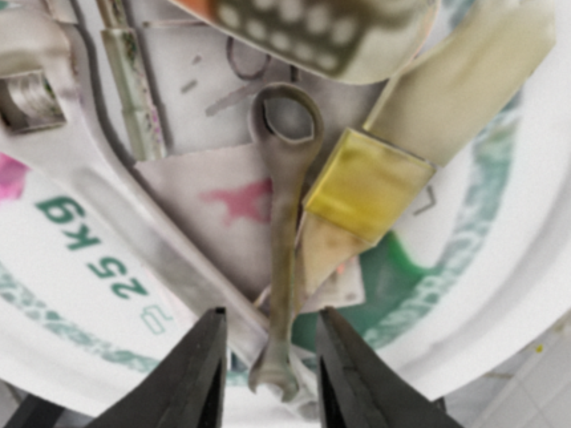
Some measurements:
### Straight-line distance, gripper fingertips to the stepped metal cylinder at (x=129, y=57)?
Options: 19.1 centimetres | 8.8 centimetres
8.8 centimetres

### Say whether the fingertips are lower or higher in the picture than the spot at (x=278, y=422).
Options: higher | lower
higher

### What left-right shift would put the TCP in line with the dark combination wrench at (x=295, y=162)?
right 0.8 centimetres

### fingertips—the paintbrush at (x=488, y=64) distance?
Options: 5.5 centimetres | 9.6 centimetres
9.6 centimetres

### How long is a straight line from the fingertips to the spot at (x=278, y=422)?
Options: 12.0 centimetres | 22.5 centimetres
12.0 centimetres

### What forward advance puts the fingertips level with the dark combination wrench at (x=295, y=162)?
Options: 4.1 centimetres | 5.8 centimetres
4.1 centimetres

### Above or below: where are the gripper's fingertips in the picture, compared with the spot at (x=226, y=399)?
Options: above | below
above

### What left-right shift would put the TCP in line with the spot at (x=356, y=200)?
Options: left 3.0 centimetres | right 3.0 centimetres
right 3.0 centimetres

